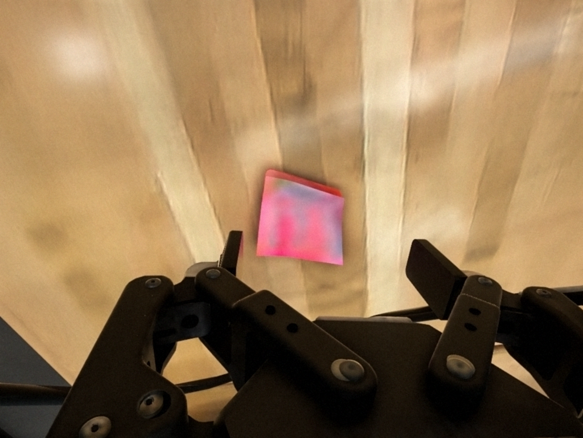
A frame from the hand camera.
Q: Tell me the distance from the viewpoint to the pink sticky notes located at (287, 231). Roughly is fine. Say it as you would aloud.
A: Twenty-two centimetres.
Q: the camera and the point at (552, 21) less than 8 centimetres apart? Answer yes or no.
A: No.
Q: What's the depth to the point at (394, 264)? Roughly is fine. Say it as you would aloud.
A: Twenty-six centimetres.
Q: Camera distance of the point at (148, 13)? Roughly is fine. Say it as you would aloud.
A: Fifteen centimetres.
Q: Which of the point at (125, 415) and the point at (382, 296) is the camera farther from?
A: The point at (382, 296).
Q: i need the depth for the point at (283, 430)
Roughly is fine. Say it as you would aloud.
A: Six centimetres.
